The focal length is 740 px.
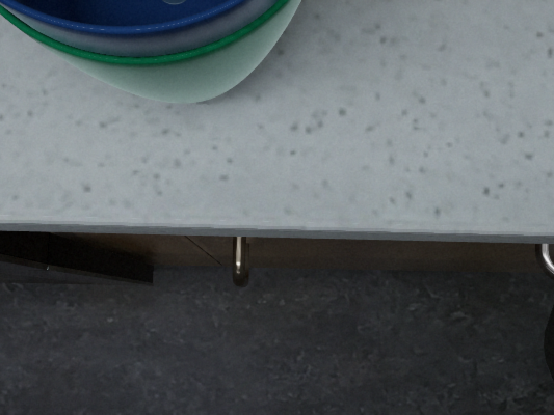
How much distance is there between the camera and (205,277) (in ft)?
3.563

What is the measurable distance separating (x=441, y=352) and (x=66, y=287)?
55.8 centimetres

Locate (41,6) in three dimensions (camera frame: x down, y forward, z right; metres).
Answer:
(-0.046, 0.168, -0.054)

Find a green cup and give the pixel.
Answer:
[133,75]

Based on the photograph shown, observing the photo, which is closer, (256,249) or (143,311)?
(256,249)

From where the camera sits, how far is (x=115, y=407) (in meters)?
1.061

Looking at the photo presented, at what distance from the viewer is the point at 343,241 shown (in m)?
0.508

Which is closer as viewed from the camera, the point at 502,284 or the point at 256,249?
the point at 256,249

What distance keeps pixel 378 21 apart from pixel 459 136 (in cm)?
4.3

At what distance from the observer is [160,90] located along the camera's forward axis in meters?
0.168

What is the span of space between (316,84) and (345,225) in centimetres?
4.3

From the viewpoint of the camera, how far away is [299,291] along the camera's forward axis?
1086 mm

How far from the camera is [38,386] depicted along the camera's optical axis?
106.3cm

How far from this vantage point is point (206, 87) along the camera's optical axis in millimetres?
174

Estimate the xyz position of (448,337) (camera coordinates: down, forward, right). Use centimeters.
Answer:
(19.1, 108.2, 25.1)

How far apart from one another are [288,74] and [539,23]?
78 mm

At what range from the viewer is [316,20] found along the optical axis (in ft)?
0.732

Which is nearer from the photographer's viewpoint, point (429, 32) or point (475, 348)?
point (429, 32)
